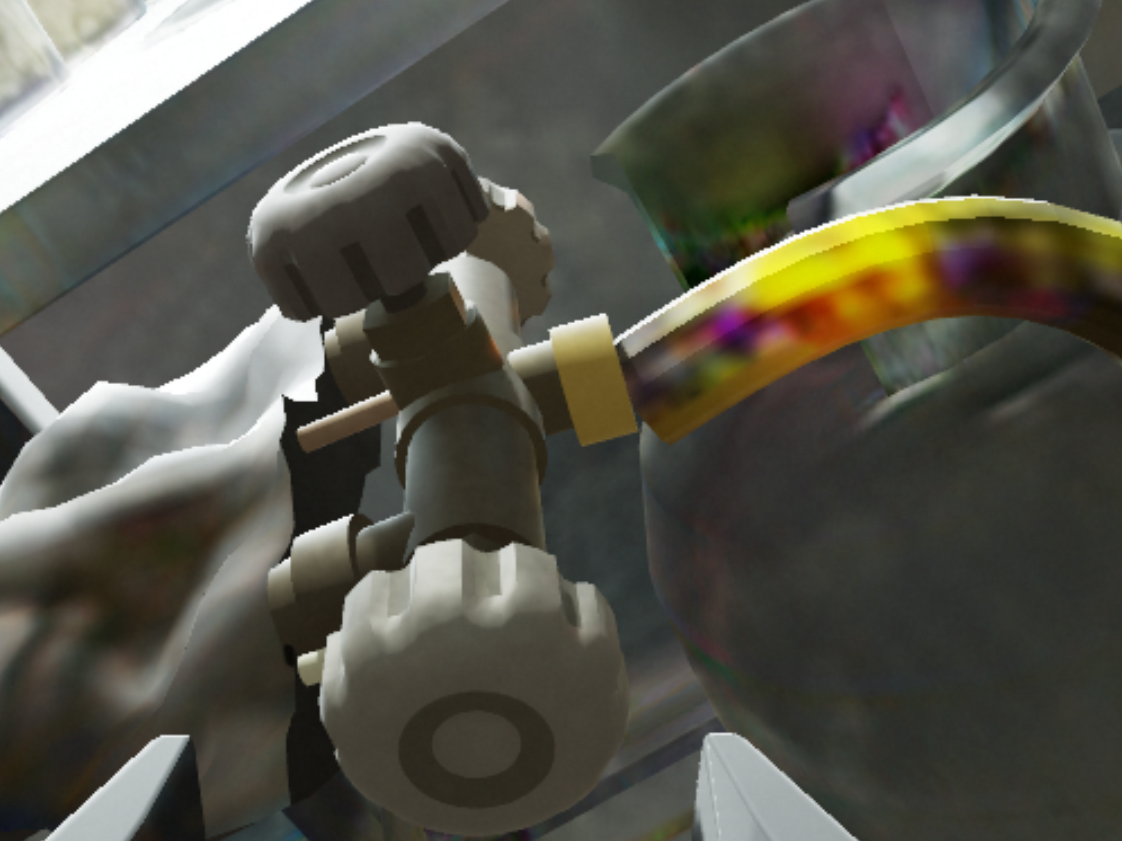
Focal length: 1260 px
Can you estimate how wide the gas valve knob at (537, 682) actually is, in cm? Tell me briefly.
2.8 centimetres, roughly.
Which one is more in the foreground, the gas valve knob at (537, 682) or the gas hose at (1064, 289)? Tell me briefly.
the gas valve knob
